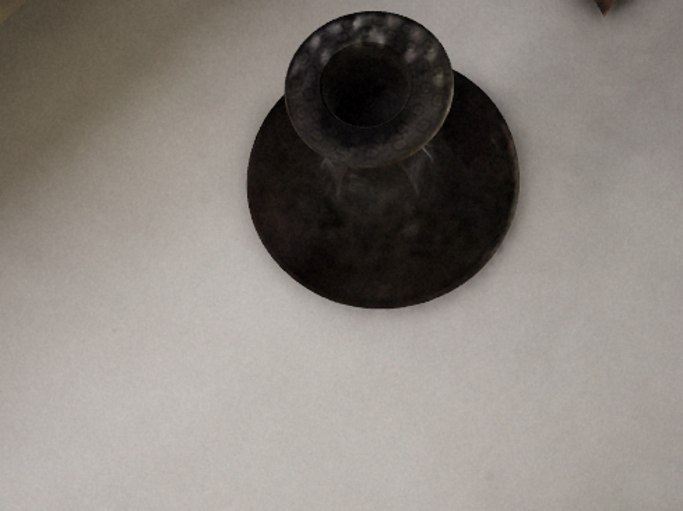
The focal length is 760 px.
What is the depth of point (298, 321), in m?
0.270
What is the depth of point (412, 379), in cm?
25.9
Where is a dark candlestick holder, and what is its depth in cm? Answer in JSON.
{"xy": [375, 193], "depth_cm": 23.7}
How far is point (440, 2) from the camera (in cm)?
28.2
